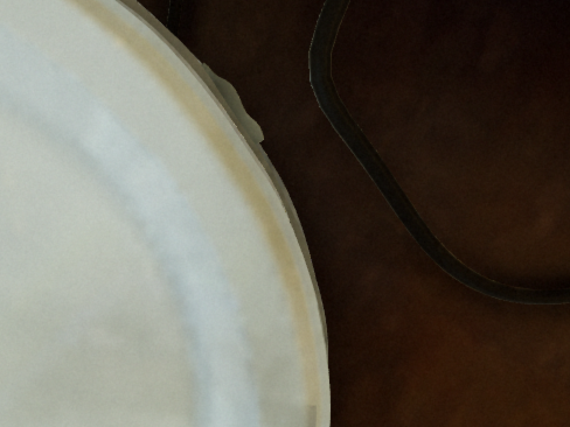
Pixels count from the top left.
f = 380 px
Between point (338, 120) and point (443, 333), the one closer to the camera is point (338, 120).
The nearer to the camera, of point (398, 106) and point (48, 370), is point (48, 370).
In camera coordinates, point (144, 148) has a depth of 3.3 inches.
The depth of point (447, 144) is 5.2 inches.
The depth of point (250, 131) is 3.9 inches.
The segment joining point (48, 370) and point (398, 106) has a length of 5.5 inches.
